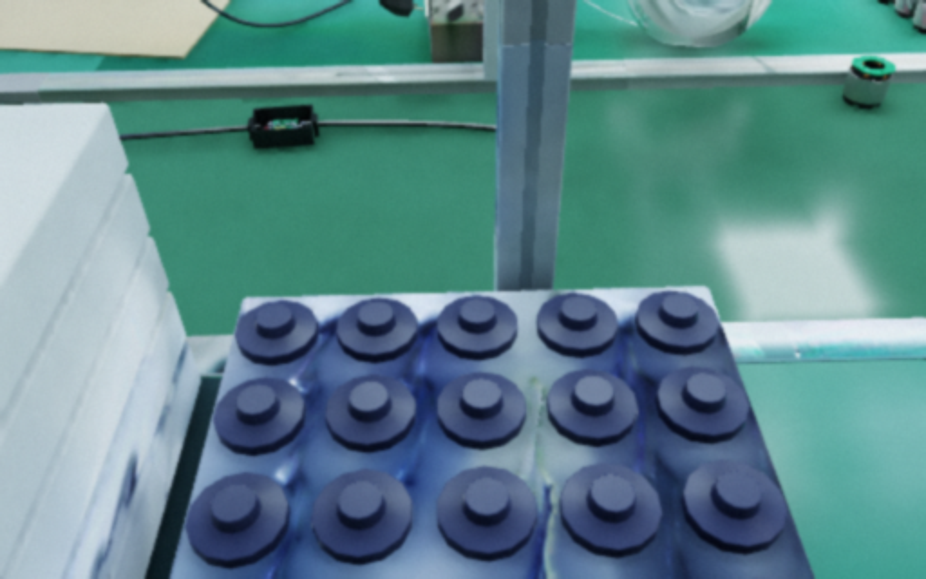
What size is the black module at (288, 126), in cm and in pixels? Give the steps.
True size: about 7.1 cm
Opposite edges: (248, 129), (318, 124)
Size in the image = sqrt((318 - 248)^2 + (129 - 124)^2) = 70 px
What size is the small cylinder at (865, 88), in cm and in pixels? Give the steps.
True size: about 5.9 cm
Opposite edges: (859, 108), (876, 56)
Size in the image = sqrt((876 - 859)^2 + (108 - 56)^2) = 55 px
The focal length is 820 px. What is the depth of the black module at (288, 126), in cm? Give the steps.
Depth = focal length * true size / size in the image = 820 * 7.1 / 70 = 83.2 cm
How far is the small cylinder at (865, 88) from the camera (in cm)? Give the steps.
Depth = focal length * true size / size in the image = 820 * 5.9 / 55 = 88.0 cm
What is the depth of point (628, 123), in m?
0.879
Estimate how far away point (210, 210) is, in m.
0.772
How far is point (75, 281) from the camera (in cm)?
40.4
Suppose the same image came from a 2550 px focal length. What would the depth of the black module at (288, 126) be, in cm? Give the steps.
Depth = focal length * true size / size in the image = 2550 * 7.1 / 70 = 258.6 cm
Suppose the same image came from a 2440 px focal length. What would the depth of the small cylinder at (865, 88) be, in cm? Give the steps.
Depth = focal length * true size / size in the image = 2440 * 5.9 / 55 = 261.7 cm
